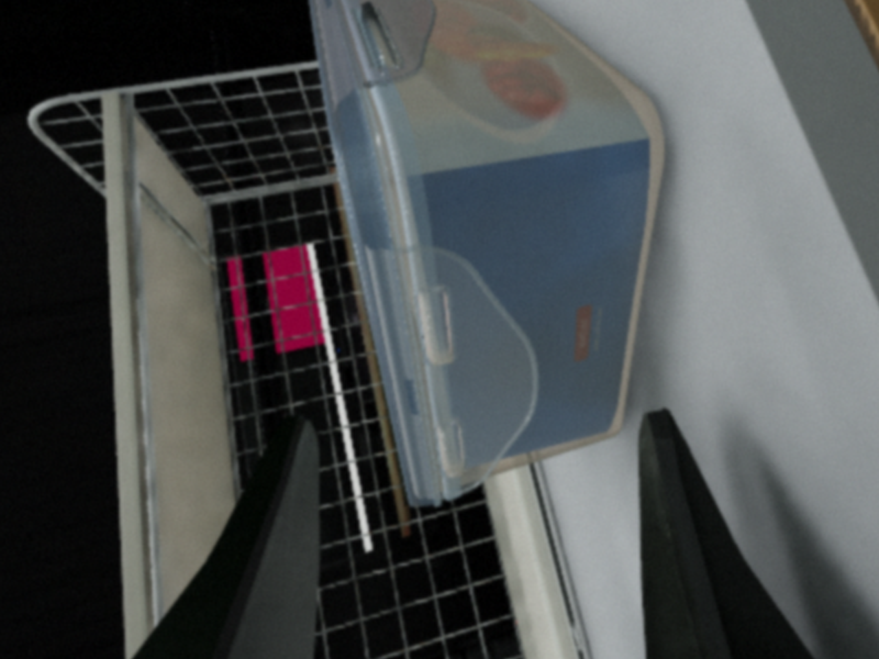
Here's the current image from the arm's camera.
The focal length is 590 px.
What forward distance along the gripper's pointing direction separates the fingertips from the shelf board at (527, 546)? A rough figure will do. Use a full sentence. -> Ignoring sideways offset, the shelf board at (527, 546) is ahead of the fingertips along the tool axis by 3 in.
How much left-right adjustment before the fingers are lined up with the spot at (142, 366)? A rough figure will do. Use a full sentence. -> To line the gripper up with the spot at (142, 366), it needs to move 7 in to the left.
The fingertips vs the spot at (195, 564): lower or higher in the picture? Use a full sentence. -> In the picture, the fingertips appear higher than the spot at (195, 564).
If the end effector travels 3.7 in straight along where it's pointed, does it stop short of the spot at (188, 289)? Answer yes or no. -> yes
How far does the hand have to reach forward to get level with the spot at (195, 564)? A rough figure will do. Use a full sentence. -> The along-axis distance from the fingertips to the spot at (195, 564) works out to 3 in.
